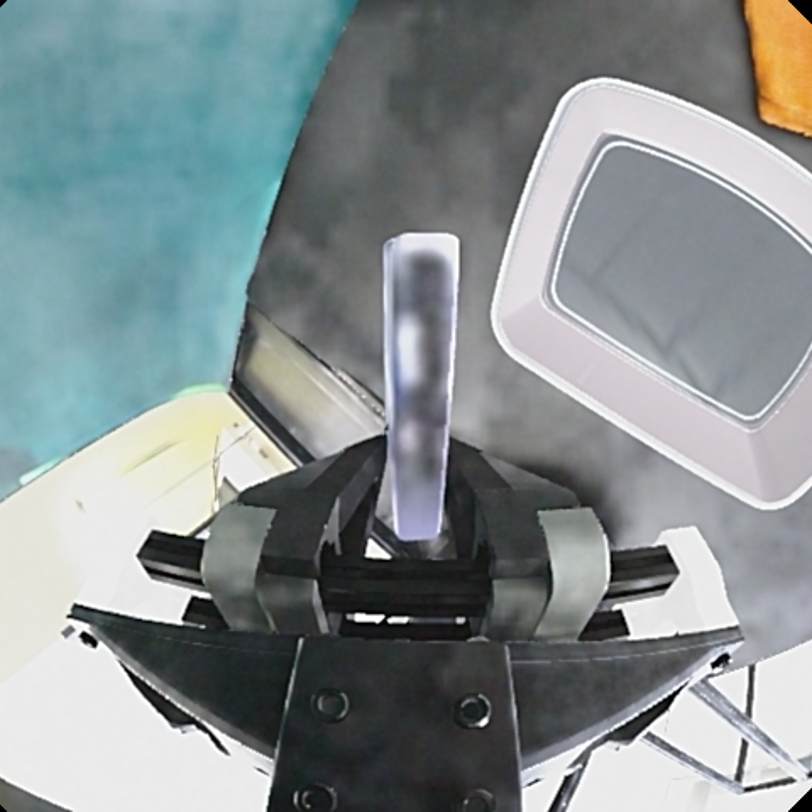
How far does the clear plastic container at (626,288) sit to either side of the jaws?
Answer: 131 mm to the right
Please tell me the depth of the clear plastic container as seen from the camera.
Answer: about 203 mm
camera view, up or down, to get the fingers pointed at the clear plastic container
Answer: up
